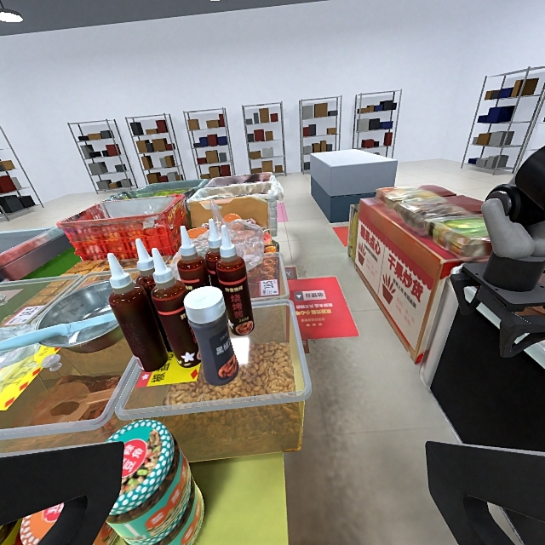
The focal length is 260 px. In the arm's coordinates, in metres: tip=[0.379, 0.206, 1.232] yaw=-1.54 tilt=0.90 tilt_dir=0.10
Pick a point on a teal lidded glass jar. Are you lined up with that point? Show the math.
Teal lidded glass jar: at (127, 526)
Spot straight below the gripper: below the picture
Gap right in the picture ≈ -0.192 m
Gap up in the picture ≈ 0.070 m
Picture right, in the arm's axes = (cos(yaw), sin(yaw)) = (cos(-1.54), sin(-1.54)) = (0.031, -1.000)
Picture up, in the arm's axes = (-sin(yaw), cos(yaw)) = (1.000, 0.031)
Move = gap right × picture right + gap up × picture up = -0.192 × (0.031, -1.000) + 0.070 × (1.000, 0.031) = (0.064, 0.194) m
New position = tip + move = (0.379, 0.206) + (0.064, 0.194) = (0.443, 0.400) m
Distance to move = √(0.064² + 0.194²) = 0.204 m
Lined up (within 0.02 m)? 0.204 ≥ 0.02, so no
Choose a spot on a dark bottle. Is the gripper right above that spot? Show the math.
Dark bottle: at (215, 347)
Spot straight below the gripper: below the picture
Gap right in the picture ≈ -0.097 m
Gap up in the picture ≈ 0.225 m
Picture right, in the arm's axes = (cos(yaw), sin(yaw)) = (cos(-1.54), sin(-1.54)) = (0.031, -1.000)
Picture up, in the arm's axes = (-sin(yaw), cos(yaw)) = (1.000, 0.031)
Move = gap right × picture right + gap up × picture up = -0.097 × (0.031, -1.000) + 0.225 × (1.000, 0.031) = (0.222, 0.104) m
New position = tip + move = (0.379, 0.206) + (0.222, 0.104) = (0.601, 0.310) m
Distance to move = √(0.222² + 0.104²) = 0.245 m
Lined up (within 0.02 m)? 0.245 ≥ 0.02, so no
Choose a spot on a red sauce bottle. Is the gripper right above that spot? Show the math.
Red sauce bottle: at (149, 355)
Spot straight below the gripper: below the picture
Gap right in the picture ≈ -0.222 m
Gap up in the picture ≈ 0.256 m
Picture right, in the arm's axes = (cos(yaw), sin(yaw)) = (cos(-1.54), sin(-1.54)) = (0.031, -1.000)
Picture up, in the arm's axes = (-sin(yaw), cos(yaw)) = (1.000, 0.031)
Move = gap right × picture right + gap up × picture up = -0.222 × (0.031, -1.000) + 0.256 × (1.000, 0.031) = (0.249, 0.230) m
New position = tip + move = (0.379, 0.206) + (0.249, 0.230) = (0.628, 0.436) m
Distance to move = √(0.249² + 0.230²) = 0.339 m
Lined up (within 0.02 m)? 0.339 ≥ 0.02, so no
